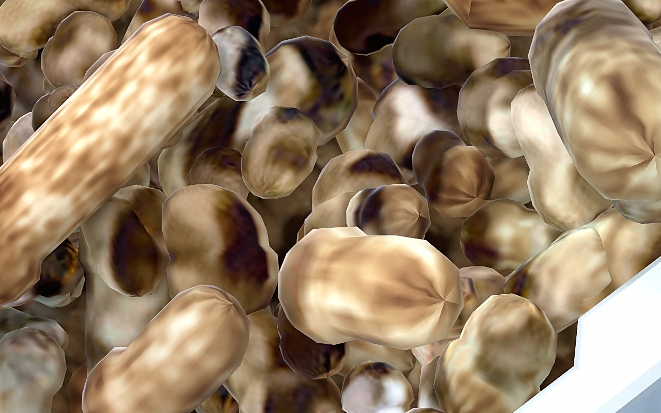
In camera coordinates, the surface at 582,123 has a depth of 0.27 metres.
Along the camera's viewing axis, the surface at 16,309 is 0.44 metres out.
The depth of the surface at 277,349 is 0.38 metres.
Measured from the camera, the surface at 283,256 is 0.43 metres away.
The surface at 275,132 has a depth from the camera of 0.40 metres.
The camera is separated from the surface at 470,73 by 0.41 metres.
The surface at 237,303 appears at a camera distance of 0.27 metres.
